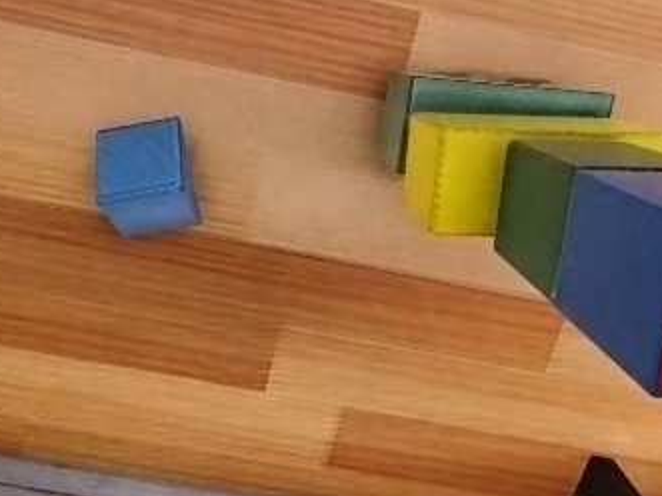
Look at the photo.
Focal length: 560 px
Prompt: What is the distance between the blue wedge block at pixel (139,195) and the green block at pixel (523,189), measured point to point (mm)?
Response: ~110 mm

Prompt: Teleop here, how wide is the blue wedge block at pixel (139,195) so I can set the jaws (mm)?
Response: ~31 mm

